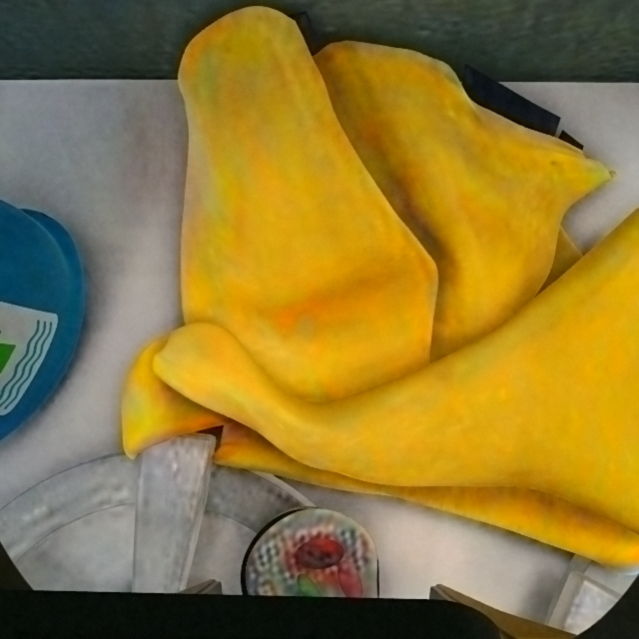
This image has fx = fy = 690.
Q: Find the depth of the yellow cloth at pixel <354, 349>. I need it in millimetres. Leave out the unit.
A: 171
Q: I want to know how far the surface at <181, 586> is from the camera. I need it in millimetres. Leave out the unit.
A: 170
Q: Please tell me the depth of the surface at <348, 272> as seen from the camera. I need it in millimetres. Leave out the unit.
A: 173
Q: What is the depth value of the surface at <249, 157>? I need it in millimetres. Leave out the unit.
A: 159
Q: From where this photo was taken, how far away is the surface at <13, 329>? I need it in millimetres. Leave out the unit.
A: 149
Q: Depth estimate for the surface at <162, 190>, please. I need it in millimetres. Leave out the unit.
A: 202
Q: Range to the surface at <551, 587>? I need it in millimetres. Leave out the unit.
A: 192
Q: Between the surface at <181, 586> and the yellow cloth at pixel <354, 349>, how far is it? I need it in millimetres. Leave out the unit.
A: 73
